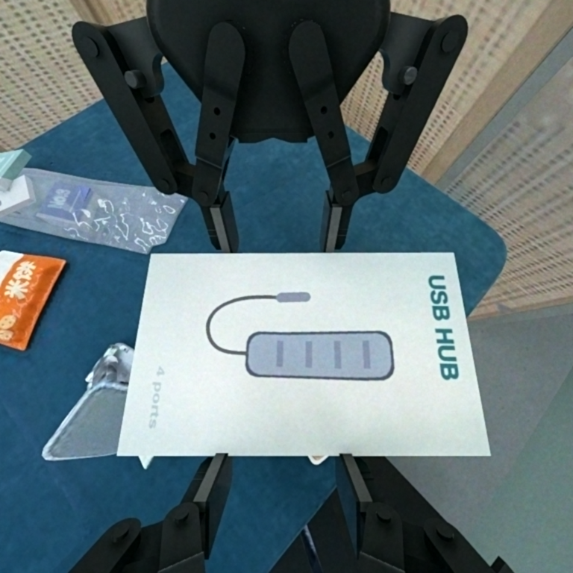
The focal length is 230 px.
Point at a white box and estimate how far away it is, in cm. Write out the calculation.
Position in the image: (232, 351)
Opposite edges: (134, 354), (472, 354)
Size in pixels = 472 - 134 = 338 px
Physical size ~ 19.4 cm
Depth = focal length * physical size / size in pixels = 230 * 19.4 / 338 = 13.2 cm
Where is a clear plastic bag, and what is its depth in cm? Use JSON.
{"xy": [81, 209], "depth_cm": 32.0}
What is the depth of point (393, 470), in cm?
41.4
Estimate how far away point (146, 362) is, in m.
0.129
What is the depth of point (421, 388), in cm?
12.6
